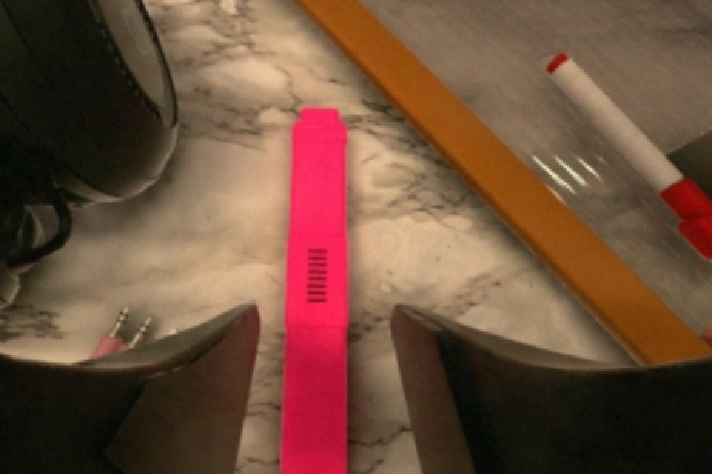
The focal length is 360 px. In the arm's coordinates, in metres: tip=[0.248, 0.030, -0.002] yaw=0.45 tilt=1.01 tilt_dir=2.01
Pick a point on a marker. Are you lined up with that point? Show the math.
Marker: at (609, 116)
Where the gripper would land if lowered straight down: (328, 307)
Offset right in the image ≈ 0.117 m
Offset up in the image ≈ 0.079 m
Image right, in the arm's axes = (cos(yaw), sin(yaw)) = (cos(0.45), sin(0.45)) = (0.900, 0.435)
Image up, in the arm's axes = (-sin(yaw), cos(yaw)) = (-0.435, 0.900)
Move = offset right × image right + offset up × image up = 0.117 × (0.900, 0.435) + 0.079 × (-0.435, 0.900) = (0.071, 0.122) m
Goal = tip + move = (0.248, 0.030) + (0.071, 0.122) = (0.319, 0.152) m
Distance to move = √(0.071² + 0.122²) = 0.141 m
Lined up (within 0.02 m)? 0.141 ≥ 0.02, so no
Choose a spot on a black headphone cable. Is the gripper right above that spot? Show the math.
Black headphone cable: at (57, 205)
Where the gripper would land if lowered straight down: (328, 307)
Offset right in the image ≈ -0.081 m
Offset up in the image ≈ 0.023 m
Image right, in the arm's axes = (cos(yaw), sin(yaw)) = (cos(0.45), sin(0.45)) = (0.900, 0.435)
Image up, in the arm's axes = (-sin(yaw), cos(yaw)) = (-0.435, 0.900)
Move = offset right × image right + offset up × image up = -0.081 × (0.900, 0.435) + 0.023 × (-0.435, 0.900) = (-0.083, -0.015) m
Goal = tip + move = (0.248, 0.030) + (-0.083, -0.015) = (0.165, 0.015) m
Distance to move = √((-0.083)² + (-0.015)²) = 0.084 m
Lined up (within 0.02 m)? 0.084 ≥ 0.02, so no
